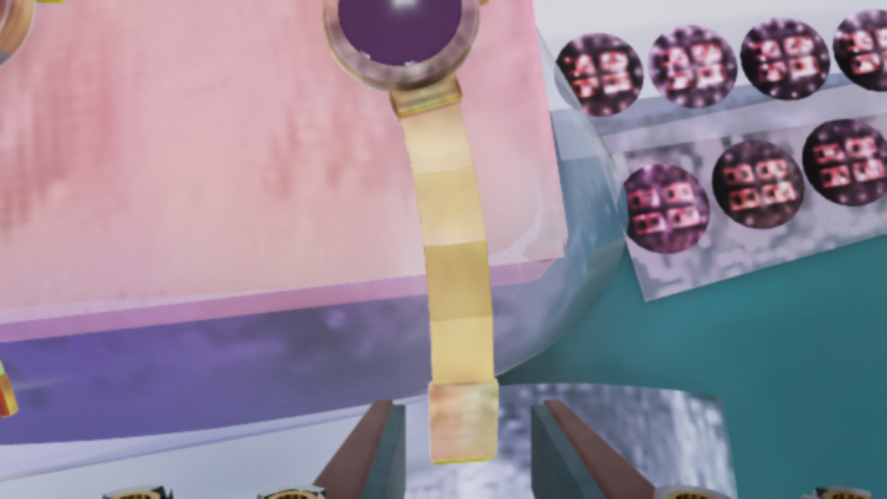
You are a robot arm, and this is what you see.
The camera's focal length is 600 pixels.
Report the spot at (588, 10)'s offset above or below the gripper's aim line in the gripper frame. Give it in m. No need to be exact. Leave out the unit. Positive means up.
0.13
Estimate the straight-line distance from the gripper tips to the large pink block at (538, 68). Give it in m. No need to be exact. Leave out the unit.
0.10
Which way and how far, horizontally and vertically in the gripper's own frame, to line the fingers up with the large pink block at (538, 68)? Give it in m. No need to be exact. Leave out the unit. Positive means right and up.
[0.02, 0.09]
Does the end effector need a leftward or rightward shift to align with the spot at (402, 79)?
left
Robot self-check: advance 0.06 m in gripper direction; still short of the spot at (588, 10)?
yep
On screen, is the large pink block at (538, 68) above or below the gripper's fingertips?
above
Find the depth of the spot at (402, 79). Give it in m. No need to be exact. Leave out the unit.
0.14
